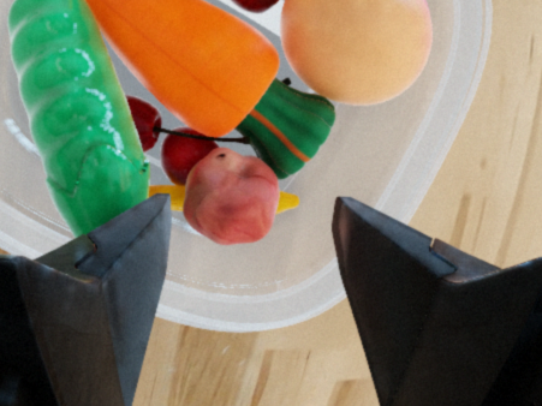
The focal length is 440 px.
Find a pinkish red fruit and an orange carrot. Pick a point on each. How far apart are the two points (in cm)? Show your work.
Pinkish red fruit: pixel (230, 202), depth ≈ 12.9 cm
Orange carrot: pixel (191, 71), depth ≈ 12.5 cm
Difference across the image ≈ 4.0 cm
Depth difference = 12.9 - 12.5 = 0.4 cm
Distance = √(difference across the image² + depth difference²) = √(4.0² + 0.4²) = 4.0 cm
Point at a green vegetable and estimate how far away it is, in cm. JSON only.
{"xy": [60, 94], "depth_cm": 11.0}
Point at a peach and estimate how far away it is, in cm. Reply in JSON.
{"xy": [383, 49], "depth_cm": 11.8}
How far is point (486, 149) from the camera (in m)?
0.201
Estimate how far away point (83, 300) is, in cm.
5.6
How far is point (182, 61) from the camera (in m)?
0.125
